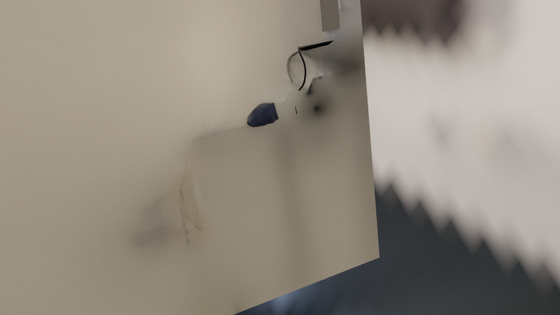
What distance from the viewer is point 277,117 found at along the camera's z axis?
6.075ft

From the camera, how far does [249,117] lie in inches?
70.99

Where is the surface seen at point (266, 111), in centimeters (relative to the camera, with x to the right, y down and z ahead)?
(-4.8, -16.2, 179.9)

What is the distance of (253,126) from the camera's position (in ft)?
5.904

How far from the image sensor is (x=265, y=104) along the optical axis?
5.943ft

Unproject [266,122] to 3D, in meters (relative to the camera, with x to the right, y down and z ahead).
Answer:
(-0.048, -0.123, 1.808)

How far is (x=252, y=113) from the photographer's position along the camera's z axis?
5.919ft

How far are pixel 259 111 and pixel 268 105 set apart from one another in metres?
0.039

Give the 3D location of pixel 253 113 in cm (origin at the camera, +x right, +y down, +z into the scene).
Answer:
(-9.5, -15.7, 180.2)

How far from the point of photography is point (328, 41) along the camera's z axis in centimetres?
185.9

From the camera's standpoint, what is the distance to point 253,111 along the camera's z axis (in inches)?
71.07

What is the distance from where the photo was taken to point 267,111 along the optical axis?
5.904 feet

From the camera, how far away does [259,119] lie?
179.2 centimetres
